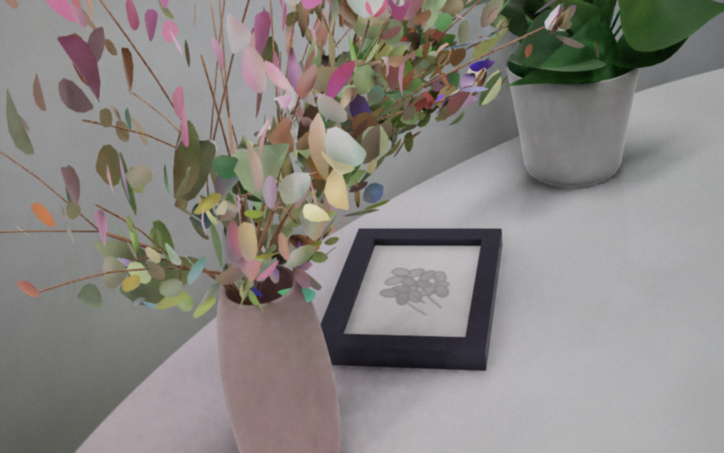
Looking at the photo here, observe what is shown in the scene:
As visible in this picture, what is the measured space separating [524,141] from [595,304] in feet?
0.665

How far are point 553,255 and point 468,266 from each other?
0.070 metres

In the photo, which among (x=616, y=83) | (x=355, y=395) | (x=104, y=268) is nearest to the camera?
(x=104, y=268)

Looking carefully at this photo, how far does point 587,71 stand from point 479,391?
0.942 ft

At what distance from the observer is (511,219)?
0.743 meters

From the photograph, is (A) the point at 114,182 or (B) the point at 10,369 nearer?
(A) the point at 114,182

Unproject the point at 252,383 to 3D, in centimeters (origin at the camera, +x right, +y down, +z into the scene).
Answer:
(-5.6, 8.1, 46.6)

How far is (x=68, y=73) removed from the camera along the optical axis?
584 millimetres

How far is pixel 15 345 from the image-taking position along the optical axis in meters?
0.620

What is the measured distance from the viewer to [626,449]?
0.507 metres

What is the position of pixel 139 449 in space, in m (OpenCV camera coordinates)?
(-0.136, 0.136, 0.552)

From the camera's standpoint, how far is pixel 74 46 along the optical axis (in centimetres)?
37.6

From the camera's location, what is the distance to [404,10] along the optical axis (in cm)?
37.8

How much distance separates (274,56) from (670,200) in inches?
18.86

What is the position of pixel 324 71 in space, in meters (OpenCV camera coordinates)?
(-0.014, -0.060, 0.351)

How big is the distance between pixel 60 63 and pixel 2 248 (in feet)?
0.414

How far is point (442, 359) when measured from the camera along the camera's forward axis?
1.908 feet

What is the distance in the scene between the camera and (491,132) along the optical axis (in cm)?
87.4

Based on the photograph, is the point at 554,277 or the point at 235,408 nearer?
the point at 235,408

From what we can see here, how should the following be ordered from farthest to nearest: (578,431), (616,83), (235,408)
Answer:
(616,83)
(578,431)
(235,408)

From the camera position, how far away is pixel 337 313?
2.056ft

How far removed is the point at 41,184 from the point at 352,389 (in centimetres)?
24.4

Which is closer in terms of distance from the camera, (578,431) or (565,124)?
(578,431)
